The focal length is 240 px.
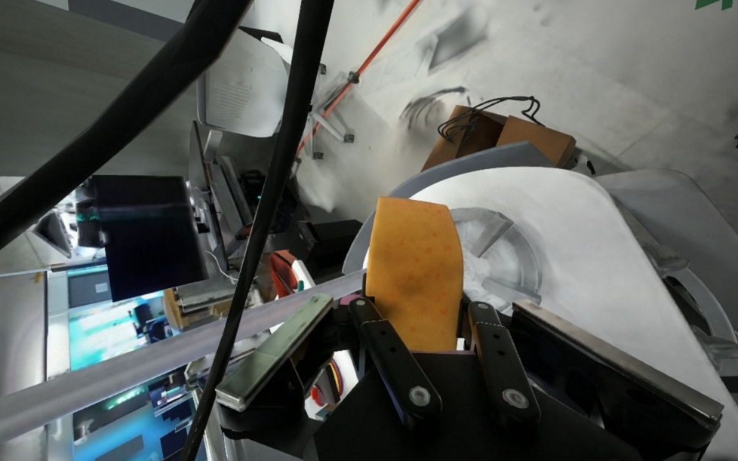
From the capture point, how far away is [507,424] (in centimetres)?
6.1

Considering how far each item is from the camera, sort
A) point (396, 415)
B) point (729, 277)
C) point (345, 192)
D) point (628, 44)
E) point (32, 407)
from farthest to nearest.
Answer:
point (345, 192), point (628, 44), point (729, 277), point (32, 407), point (396, 415)

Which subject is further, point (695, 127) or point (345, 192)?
point (345, 192)

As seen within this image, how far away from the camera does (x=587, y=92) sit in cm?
83.2

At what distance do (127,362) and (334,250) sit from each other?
4.215 feet

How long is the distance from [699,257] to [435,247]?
0.42 m

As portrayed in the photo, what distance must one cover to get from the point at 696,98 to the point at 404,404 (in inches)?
45.53

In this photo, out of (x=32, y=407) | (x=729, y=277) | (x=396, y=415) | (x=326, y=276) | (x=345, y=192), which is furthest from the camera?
(x=345, y=192)

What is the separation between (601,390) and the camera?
79 millimetres

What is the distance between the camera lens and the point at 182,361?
0.623 feet

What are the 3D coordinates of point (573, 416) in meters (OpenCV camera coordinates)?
(0.057, 0.052, 0.068)

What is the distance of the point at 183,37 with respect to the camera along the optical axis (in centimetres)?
3.3

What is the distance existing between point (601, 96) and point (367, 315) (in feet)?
3.73

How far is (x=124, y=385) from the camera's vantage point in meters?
0.17

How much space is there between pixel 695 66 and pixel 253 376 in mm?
1207

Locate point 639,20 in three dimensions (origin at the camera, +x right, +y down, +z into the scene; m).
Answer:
(0.798, -0.620, 0.738)

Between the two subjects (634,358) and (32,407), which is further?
(32,407)

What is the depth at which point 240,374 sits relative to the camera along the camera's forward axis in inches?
2.70

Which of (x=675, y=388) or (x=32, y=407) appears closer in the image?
(x=675, y=388)

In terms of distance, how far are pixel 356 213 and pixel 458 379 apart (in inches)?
65.15

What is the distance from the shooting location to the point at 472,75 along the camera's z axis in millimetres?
1079

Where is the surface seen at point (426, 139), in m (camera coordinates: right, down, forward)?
(0.295, -0.473, 1.269)

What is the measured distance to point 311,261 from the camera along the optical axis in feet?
4.55
